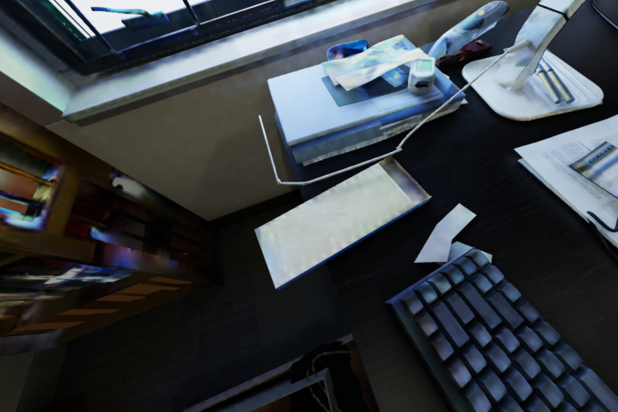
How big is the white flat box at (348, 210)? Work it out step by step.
True span ≈ 24.9 cm
Edges: (265, 260), (410, 175)
Span in pixels = √((410 - 265)² + (260 - 175)²) = 168 px
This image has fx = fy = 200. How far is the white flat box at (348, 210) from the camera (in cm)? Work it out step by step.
Distance = focal length · true span / span in pixels = 200 · 24.9 / 168 = 29.6 cm
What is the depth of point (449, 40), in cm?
40.0
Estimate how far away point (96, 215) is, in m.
0.598
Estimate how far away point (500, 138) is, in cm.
33.5
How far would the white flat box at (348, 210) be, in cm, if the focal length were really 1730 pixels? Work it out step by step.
Distance = focal length · true span / span in pixels = 1730 · 24.9 / 168 = 256.4 cm
